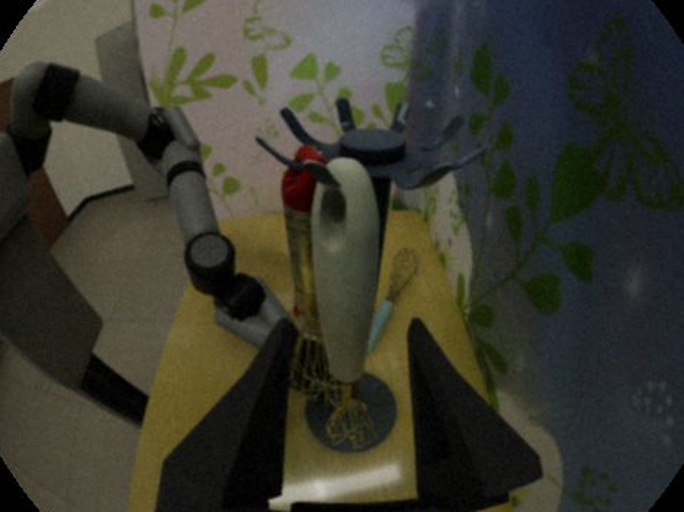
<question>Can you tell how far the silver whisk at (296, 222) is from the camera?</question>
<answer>110 millimetres.</answer>
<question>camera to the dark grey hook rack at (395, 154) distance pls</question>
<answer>97 millimetres.</answer>
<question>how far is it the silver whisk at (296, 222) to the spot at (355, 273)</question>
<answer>33 millimetres.</answer>
